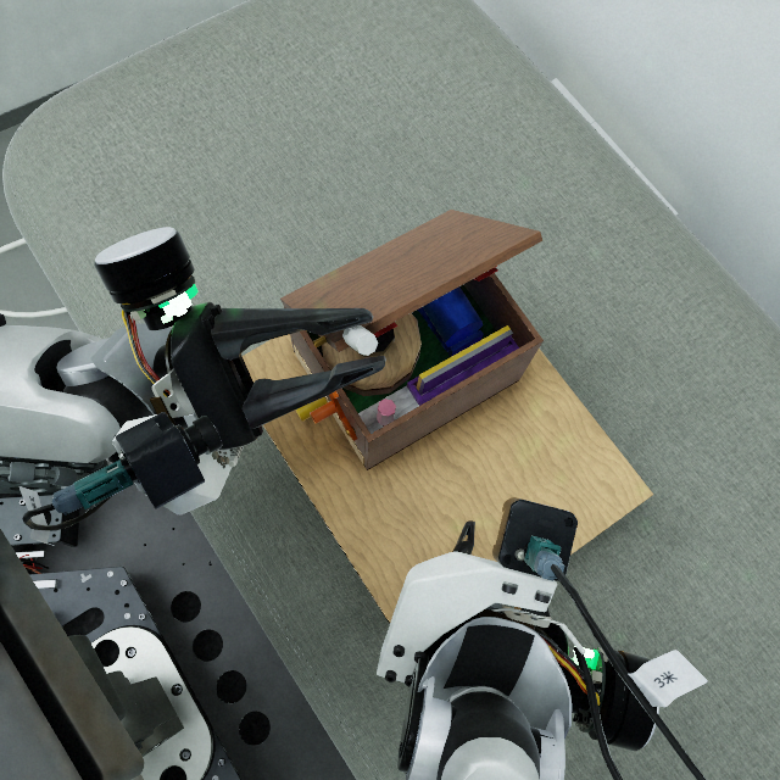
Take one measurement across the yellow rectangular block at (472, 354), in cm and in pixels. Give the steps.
Physical size ≈ 7.3 cm
Opposite edges: (416, 386), (512, 332)
Size in pixels = √((512 − 416)² + (386 − 332)²) = 110 px
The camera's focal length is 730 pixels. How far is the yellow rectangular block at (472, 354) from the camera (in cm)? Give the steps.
Distance from the camera = focal length × physical size / size in pixels = 730 × 7.3 / 110 = 48.4 cm
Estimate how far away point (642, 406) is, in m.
0.63
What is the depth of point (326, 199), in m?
0.69
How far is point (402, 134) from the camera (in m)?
0.72
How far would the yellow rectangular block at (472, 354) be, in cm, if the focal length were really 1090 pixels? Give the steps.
Distance from the camera = focal length × physical size / size in pixels = 1090 × 7.3 / 110 = 72.3 cm
